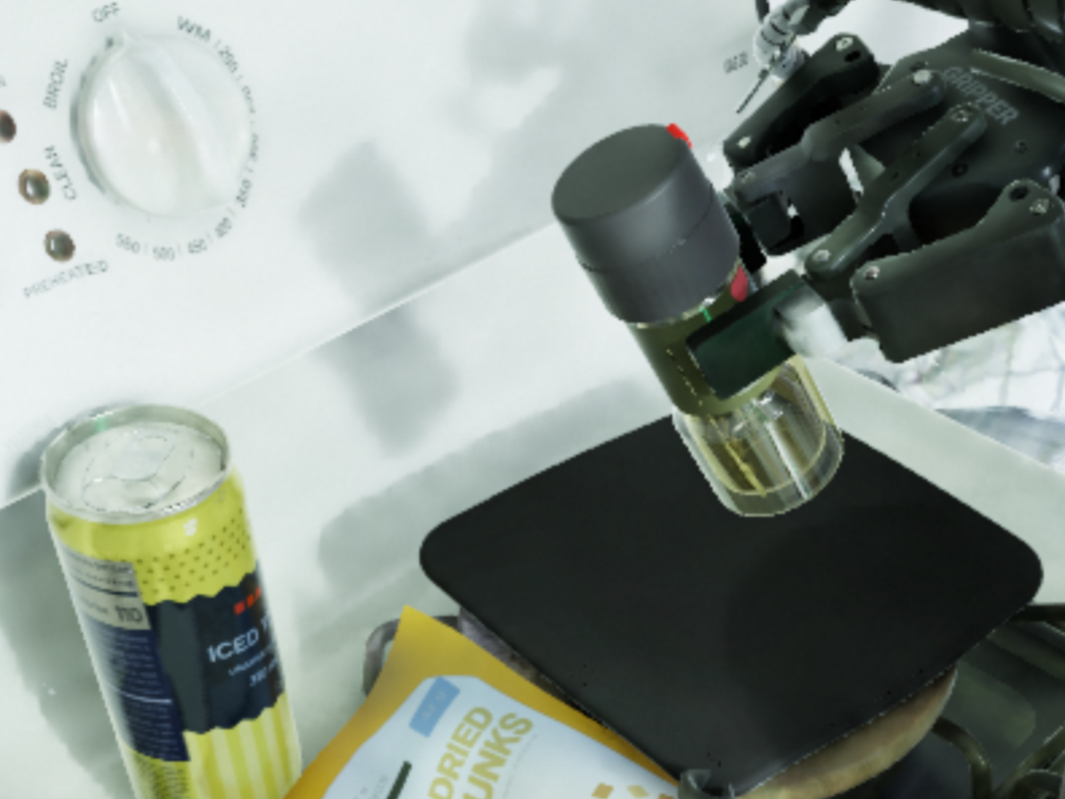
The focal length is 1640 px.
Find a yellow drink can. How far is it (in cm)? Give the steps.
Location: (143, 466)
Edges: (88, 647), (268, 595)
Size in pixels = sqrt((268 - 88)^2 + (647 - 595)^2) = 187 px
Actual size: about 5.5 cm
Depth = focal length * actual size / size in pixels = 1640 * 5.5 / 187 = 48.2 cm
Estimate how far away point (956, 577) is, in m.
0.599
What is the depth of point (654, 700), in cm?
54.3
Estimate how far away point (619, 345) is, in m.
0.756
